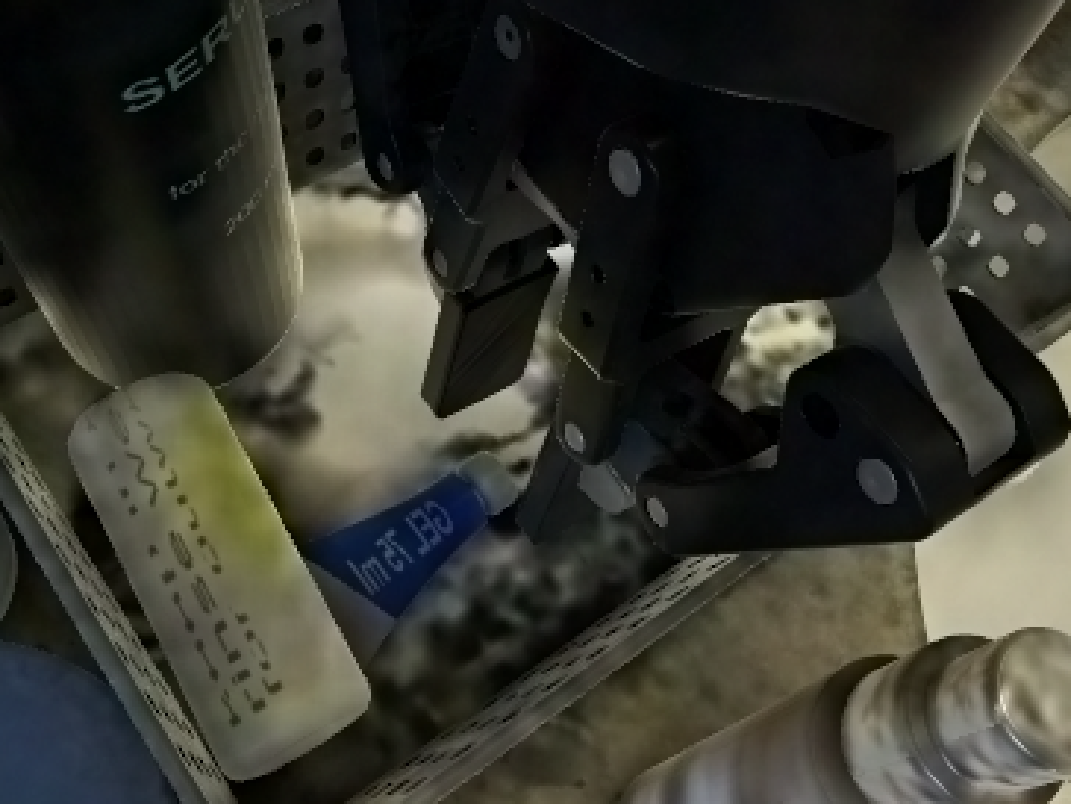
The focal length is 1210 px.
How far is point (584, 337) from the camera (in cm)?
17.1
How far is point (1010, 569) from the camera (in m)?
0.476
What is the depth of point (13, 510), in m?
0.197
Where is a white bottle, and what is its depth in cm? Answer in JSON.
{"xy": [266, 678], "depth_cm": 21.9}
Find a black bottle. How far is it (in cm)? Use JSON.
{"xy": [133, 178], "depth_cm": 19.5}
